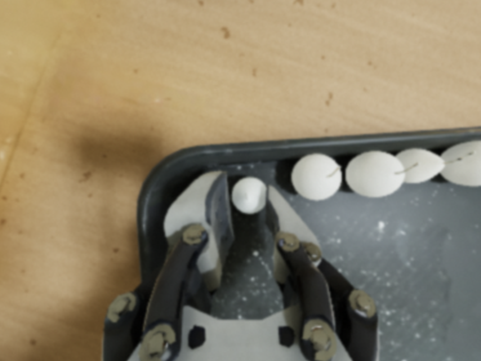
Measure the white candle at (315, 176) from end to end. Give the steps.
True span ~ 3.1 cm
Opposite edges: (291, 176), (341, 176)
Apparent span = 341 - 291 = 50 px
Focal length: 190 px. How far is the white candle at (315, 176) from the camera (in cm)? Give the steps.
Distance = focal length * true span / apparent span = 190 * 3.1 / 50 = 11.8 cm
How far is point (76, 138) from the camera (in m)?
0.15
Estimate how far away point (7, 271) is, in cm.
15.4
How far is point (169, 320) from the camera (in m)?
0.05
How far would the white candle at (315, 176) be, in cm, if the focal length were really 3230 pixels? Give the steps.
Distance = focal length * true span / apparent span = 3230 * 3.1 / 50 = 200.3 cm
